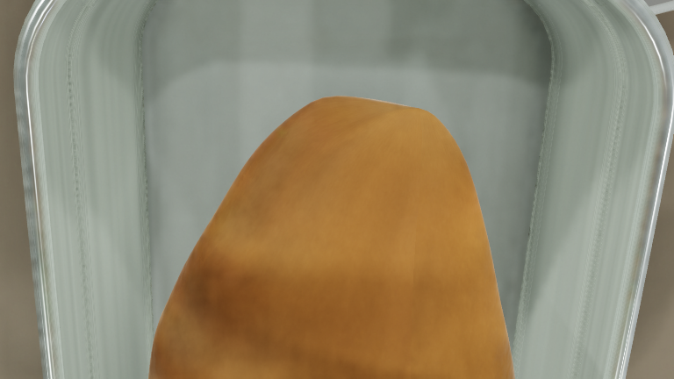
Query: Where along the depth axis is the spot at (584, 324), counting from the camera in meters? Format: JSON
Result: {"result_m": 0.181}
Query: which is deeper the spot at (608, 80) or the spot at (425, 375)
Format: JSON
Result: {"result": "spot at (608, 80)"}
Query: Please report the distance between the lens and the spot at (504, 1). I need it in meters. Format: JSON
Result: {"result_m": 0.195}
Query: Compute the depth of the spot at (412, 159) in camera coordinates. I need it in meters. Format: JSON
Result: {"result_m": 0.113}
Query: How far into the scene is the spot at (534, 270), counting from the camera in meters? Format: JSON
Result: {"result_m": 0.213}
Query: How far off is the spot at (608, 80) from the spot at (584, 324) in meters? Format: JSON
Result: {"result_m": 0.058}
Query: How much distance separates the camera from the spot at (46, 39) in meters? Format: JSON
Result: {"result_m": 0.147}
